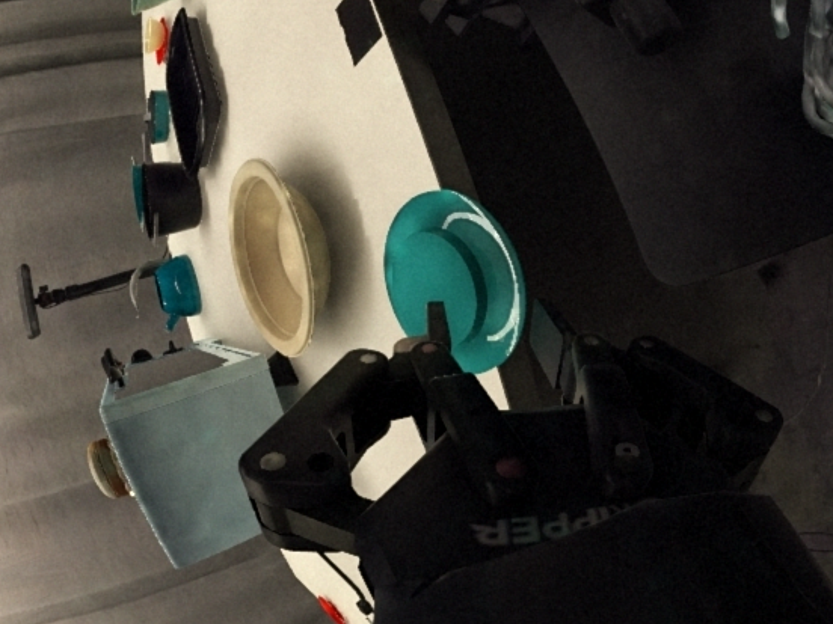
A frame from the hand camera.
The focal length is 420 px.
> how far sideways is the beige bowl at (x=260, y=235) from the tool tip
171 millimetres to the left
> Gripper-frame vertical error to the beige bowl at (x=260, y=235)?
12 millimetres down
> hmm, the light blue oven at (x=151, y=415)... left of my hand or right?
left
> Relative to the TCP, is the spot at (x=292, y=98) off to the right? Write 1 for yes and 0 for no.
0
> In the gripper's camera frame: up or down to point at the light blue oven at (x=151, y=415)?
down
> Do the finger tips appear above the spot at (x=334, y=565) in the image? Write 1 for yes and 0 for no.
1
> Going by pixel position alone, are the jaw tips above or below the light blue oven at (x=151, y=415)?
above
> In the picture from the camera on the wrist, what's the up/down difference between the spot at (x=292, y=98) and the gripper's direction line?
106 millimetres up
